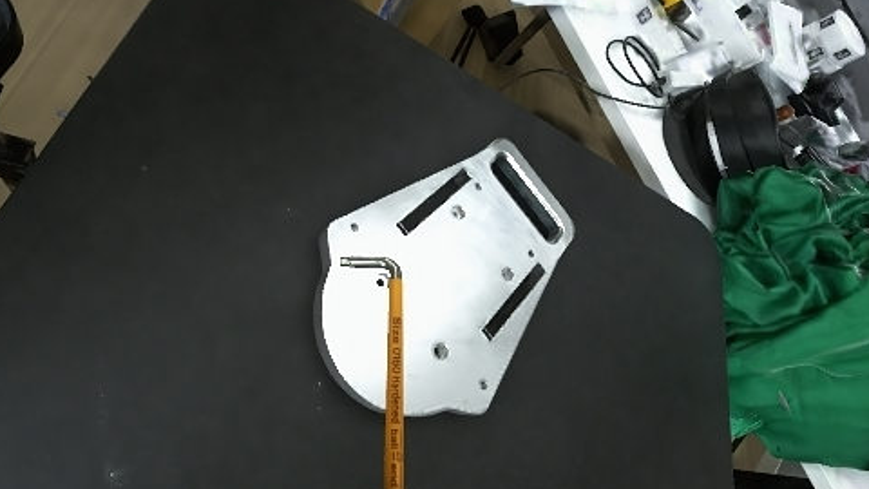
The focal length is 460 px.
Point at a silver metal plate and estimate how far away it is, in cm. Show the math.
Position in the image: (453, 279)
Endpoints: (397, 190), (497, 389)
Size in pixels = √((497 − 397)² + (389 − 190)²) = 223 px
True size ≈ 18.0 cm
Depth = focal length × true size ÷ size in pixels = 460 × 18.0 ÷ 223 = 37.1 cm
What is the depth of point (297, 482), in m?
0.303
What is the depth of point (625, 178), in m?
0.561
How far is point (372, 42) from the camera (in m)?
0.440
